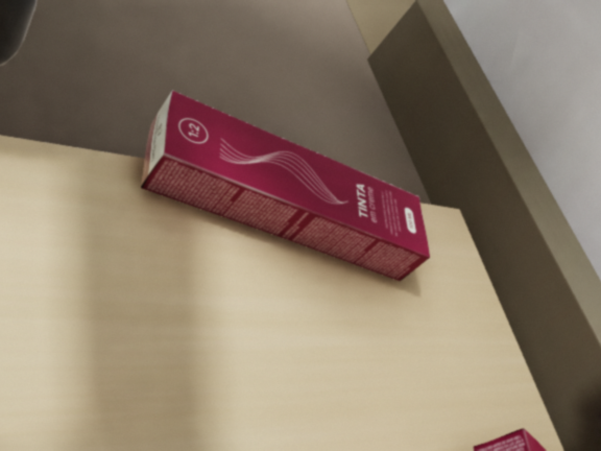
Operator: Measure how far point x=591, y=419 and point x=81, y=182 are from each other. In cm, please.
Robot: 34.1
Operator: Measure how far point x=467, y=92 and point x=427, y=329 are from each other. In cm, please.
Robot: 22.0
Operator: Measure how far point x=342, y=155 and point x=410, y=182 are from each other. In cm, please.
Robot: 6.8
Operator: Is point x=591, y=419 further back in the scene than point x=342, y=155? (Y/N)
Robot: N
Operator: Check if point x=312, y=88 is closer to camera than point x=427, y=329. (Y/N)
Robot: N
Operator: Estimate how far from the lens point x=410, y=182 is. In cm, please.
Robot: 56.9
